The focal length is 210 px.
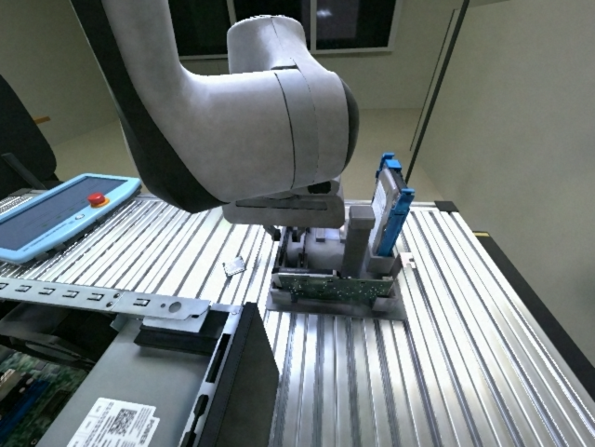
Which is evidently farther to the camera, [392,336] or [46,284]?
[392,336]

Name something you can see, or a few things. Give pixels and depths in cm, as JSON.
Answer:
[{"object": "teach pendant", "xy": [37, 235], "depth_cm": 44.4}, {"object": "graphics card", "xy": [308, 280], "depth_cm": 28.2}, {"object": "silver cpu chip", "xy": [232, 265], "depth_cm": 39.0}]

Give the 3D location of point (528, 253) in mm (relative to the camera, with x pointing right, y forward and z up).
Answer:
(1161, 1077, -152)

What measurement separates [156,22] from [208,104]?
4.2cm

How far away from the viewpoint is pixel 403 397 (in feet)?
0.81

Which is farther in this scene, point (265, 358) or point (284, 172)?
point (265, 358)

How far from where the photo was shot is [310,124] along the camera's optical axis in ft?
0.49

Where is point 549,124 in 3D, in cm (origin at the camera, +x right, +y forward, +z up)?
(118.1, 100.3, 46.3)

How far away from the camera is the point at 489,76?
139.2 centimetres

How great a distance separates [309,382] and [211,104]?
302 mm

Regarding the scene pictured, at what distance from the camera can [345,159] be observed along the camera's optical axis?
0.17 metres

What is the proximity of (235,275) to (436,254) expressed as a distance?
370mm

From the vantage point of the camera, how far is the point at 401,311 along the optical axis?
12.33 inches

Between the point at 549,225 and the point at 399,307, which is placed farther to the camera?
the point at 549,225

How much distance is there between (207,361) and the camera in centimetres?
14.0

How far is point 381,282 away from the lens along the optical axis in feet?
0.87

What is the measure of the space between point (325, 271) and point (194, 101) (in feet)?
0.74

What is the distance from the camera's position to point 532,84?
1.10 m
